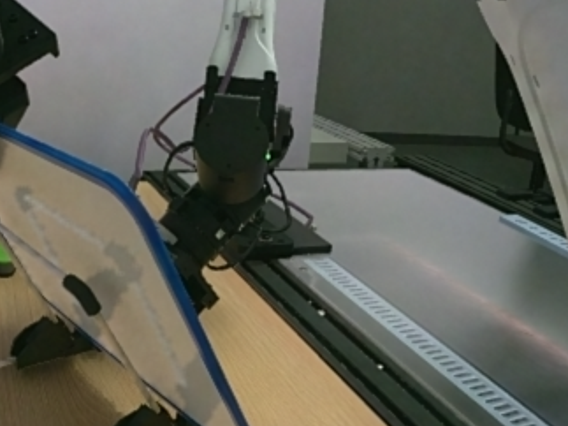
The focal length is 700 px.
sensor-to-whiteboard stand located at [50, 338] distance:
51 centimeters
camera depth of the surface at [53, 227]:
39 centimeters
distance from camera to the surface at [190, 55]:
110 centimeters
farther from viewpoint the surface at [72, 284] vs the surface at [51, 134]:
The surface at [51, 134]
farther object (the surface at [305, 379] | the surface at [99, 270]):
The surface at [305, 379]
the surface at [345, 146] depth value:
152 centimeters
